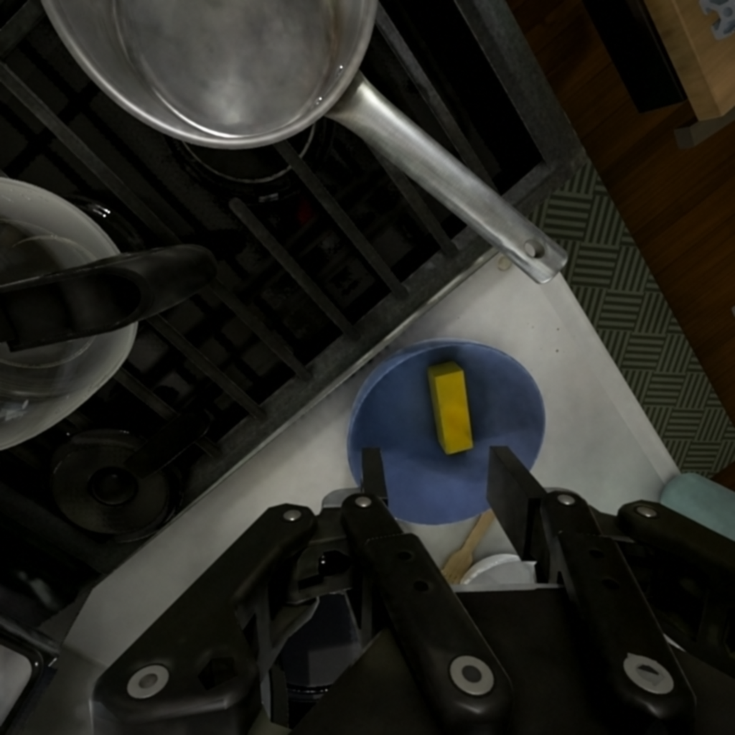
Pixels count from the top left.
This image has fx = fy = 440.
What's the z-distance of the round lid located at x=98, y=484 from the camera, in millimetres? The round lid located at x=98, y=484 is at a depth of 353 mm.
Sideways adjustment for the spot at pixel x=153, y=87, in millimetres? The lateral offset of the spot at pixel x=153, y=87 from the gripper fingertips is 153 mm to the left.
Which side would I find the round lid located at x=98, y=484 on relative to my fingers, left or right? The lateral correction needed for the round lid located at x=98, y=484 is to the left.
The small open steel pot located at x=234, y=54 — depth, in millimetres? The depth of the small open steel pot located at x=234, y=54 is 276 mm.
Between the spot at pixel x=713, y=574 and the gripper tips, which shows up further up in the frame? The gripper tips are further up in the frame.
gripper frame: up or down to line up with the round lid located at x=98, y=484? In the gripper frame, pointing straight at the round lid located at x=98, y=484 requires the gripper to move down.
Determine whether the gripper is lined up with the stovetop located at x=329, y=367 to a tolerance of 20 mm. No.
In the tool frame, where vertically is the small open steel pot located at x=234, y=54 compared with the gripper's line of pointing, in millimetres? Viewed through the wrist-mounted camera, the small open steel pot located at x=234, y=54 is displaced vertically from the gripper's boresight by 205 mm up.
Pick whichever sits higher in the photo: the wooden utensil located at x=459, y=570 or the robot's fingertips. In the photo, the robot's fingertips appear higher than the wooden utensil located at x=459, y=570.
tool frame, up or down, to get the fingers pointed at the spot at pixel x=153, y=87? In the gripper frame, the vertical direction toward the spot at pixel x=153, y=87 is up.
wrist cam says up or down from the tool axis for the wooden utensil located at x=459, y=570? In the camera picture, the jaws need to travel toward the wooden utensil located at x=459, y=570 by going down.
